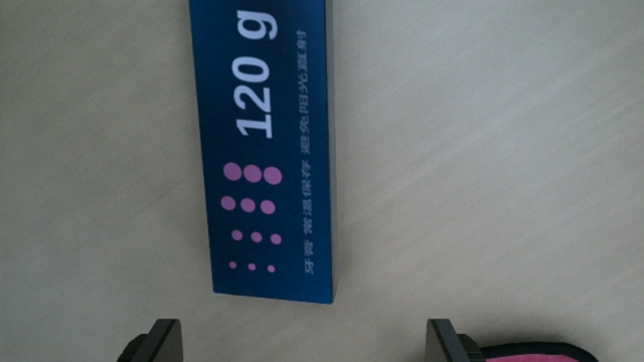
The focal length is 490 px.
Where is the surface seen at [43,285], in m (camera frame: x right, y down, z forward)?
(-0.154, 0.058, 0.273)

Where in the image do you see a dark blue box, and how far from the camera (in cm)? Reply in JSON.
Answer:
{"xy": [291, 83], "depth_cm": 21.0}

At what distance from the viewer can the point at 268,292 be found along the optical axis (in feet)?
0.762

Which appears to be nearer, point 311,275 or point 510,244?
point 311,275

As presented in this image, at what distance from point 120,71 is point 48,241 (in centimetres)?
10.2

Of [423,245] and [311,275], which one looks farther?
[423,245]

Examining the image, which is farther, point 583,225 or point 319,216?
point 583,225

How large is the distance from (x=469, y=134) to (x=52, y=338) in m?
0.257

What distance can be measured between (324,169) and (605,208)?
15.3 cm

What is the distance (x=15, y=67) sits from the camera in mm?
246

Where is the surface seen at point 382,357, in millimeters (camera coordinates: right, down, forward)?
(35, 100, 279)

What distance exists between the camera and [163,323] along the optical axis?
0.533 feet

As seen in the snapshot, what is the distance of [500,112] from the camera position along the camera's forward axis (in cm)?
24.6

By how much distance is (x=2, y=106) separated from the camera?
0.250 meters

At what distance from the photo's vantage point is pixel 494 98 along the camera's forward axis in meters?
0.244

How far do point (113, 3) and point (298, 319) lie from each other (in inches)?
7.44

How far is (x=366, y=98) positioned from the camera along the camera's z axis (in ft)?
0.805

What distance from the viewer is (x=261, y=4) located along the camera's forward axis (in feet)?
0.665
